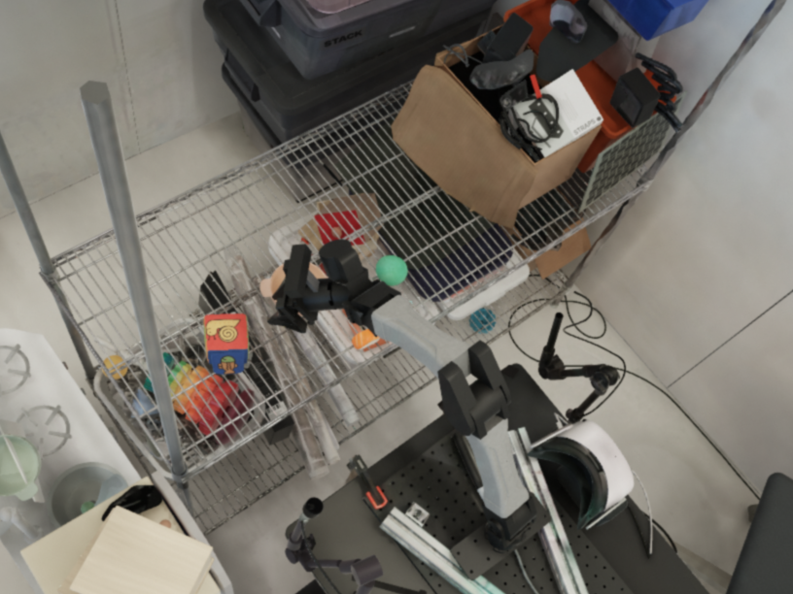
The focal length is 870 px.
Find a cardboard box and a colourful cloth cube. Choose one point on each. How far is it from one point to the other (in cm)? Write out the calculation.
Cardboard box: at (476, 175), depth ≈ 194.6 cm
Colourful cloth cube: at (225, 346), depth ≈ 167.8 cm
Gap across the image ≈ 62.6 cm
Depth gap = 194.6 - 167.8 = 26.8 cm
Distance = √(gap across the image² + depth gap²) = √(62.6² + 26.8²) = 68.1 cm
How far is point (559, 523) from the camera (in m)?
1.669
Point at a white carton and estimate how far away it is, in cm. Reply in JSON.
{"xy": [579, 113], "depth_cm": 185.0}
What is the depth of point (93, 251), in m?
2.557
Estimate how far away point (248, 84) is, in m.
2.266
